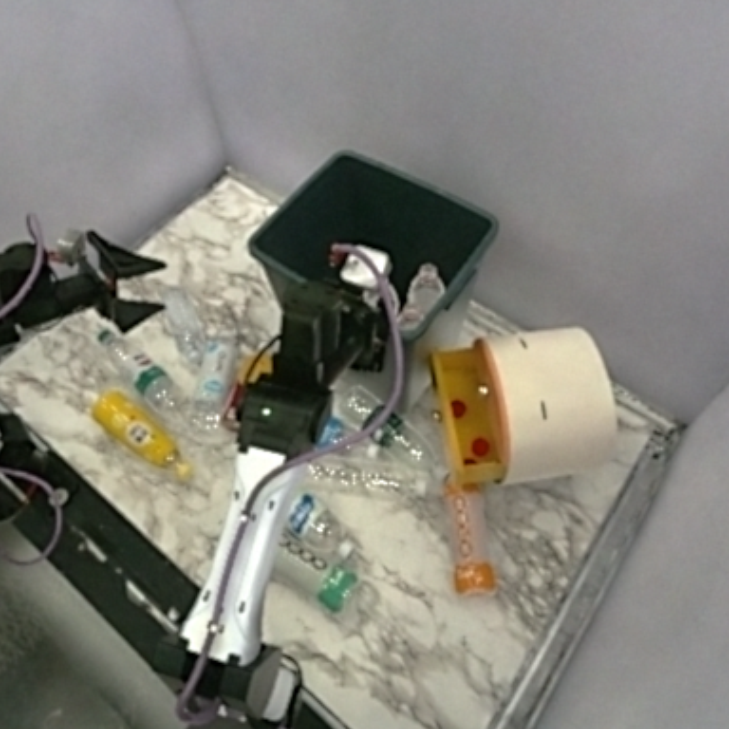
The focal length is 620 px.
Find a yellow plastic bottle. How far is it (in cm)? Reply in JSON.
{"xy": [124, 414], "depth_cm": 110.7}
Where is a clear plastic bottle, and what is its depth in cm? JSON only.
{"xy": [130, 361], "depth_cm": 117.2}
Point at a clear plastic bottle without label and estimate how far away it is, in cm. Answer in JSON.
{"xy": [361, 475], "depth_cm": 103.6}
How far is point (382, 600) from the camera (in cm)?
98.6
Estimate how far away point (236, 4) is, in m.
1.128
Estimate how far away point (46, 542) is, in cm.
105.3
